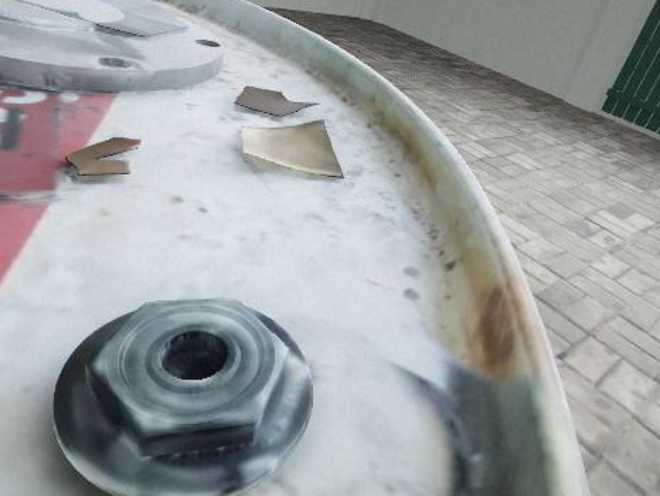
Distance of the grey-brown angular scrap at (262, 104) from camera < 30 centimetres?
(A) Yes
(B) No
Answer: (A) Yes
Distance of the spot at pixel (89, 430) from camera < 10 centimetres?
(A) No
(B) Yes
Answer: (B) Yes
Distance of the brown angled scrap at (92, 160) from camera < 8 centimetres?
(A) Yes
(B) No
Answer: (B) No
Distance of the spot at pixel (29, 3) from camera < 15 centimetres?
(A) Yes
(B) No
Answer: (B) No
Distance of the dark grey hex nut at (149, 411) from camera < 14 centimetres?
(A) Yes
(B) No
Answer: (A) Yes
